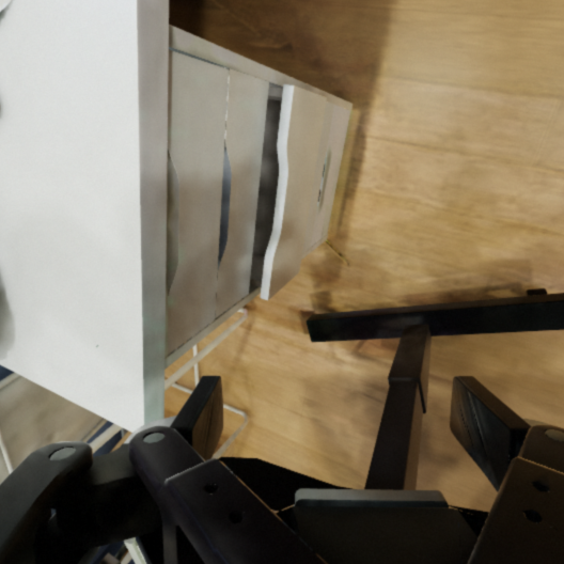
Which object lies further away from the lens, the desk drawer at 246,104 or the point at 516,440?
the desk drawer at 246,104
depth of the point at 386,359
1100 millimeters
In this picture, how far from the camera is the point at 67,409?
1159 millimeters
